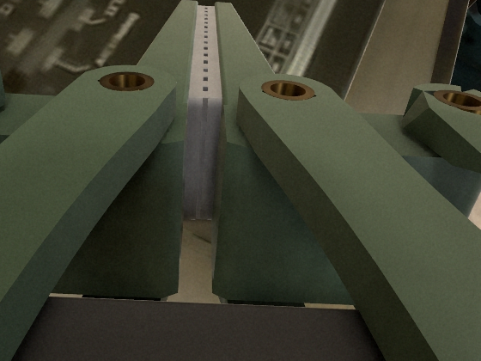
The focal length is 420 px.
Only counting the approach direction, the surface at (435, 6) is forward of the fingertip plane by 8.8 cm.
Relative to the end effector, the surface at (435, 6) falls on the right.
